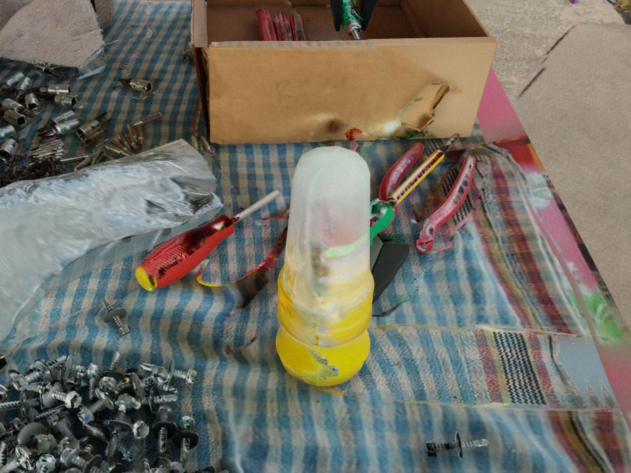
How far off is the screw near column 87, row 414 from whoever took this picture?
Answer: around 13.7 inches
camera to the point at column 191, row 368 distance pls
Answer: around 15.6 inches
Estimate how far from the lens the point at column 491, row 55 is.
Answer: around 20.8 inches
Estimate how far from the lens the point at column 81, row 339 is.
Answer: around 15.9 inches
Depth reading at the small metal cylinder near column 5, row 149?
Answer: around 21.0 inches
